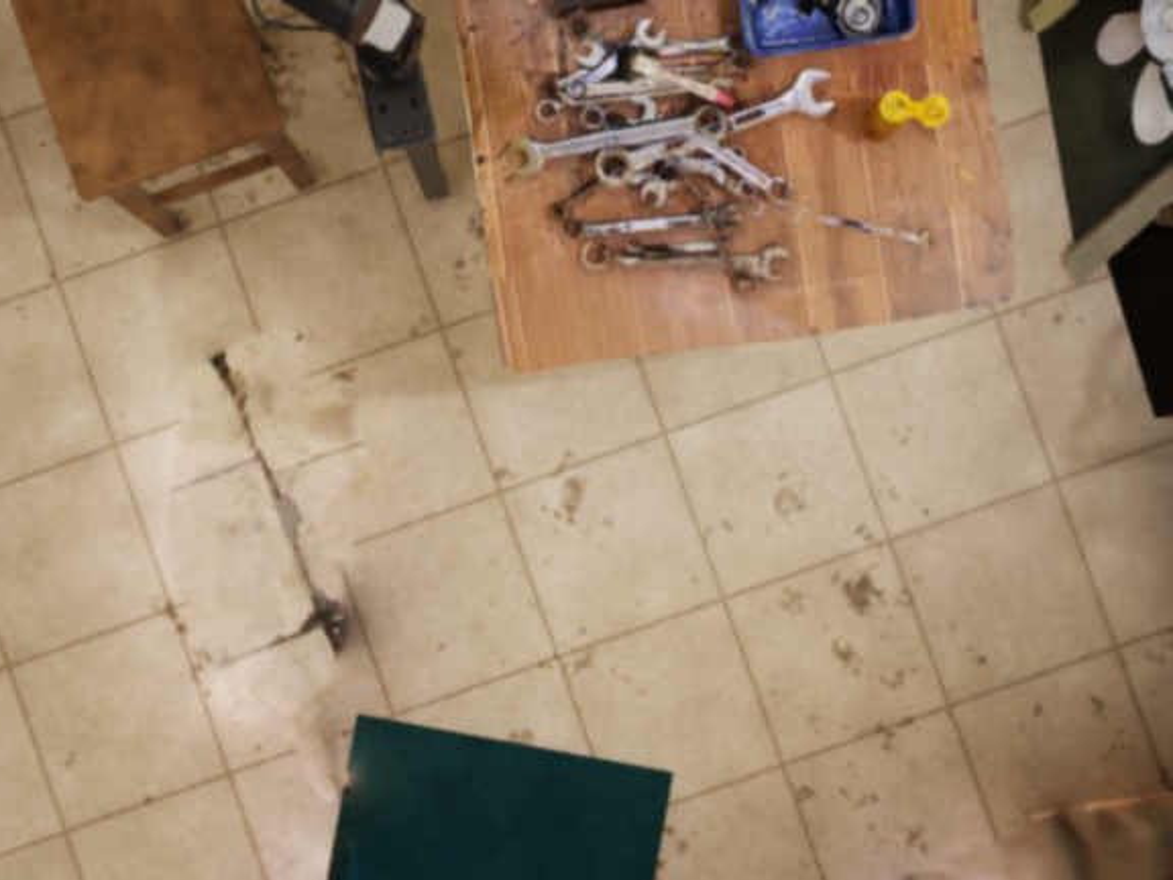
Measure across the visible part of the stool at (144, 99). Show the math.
Real size ≈ 31.8 cm
Edges: (55, 131), (262, 58)
Size in the image = √((262 - 55)² + (131 - 58)²) = 219 px
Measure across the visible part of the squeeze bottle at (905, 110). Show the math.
Real size ≈ 11.5 cm
Edges: (859, 125), (944, 98)
Size in the image = √((944 - 859)² + (125 - 98)²) = 89 px
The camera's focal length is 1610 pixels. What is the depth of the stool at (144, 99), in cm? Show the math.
Depth = focal length · real size / size in the image = 1610 · 31.8 / 219 = 233.8 cm
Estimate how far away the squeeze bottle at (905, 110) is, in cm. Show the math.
Depth = focal length · real size / size in the image = 1610 · 11.5 / 89 = 208.0 cm
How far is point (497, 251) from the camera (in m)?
2.051
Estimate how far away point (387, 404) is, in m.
2.771
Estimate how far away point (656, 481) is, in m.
2.757
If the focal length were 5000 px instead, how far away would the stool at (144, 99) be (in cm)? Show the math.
Depth = focal length · real size / size in the image = 5000 · 31.8 / 219 = 726.0 cm
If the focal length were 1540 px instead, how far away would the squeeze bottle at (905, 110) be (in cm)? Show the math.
Depth = focal length · real size / size in the image = 1540 · 11.5 / 89 = 199.0 cm
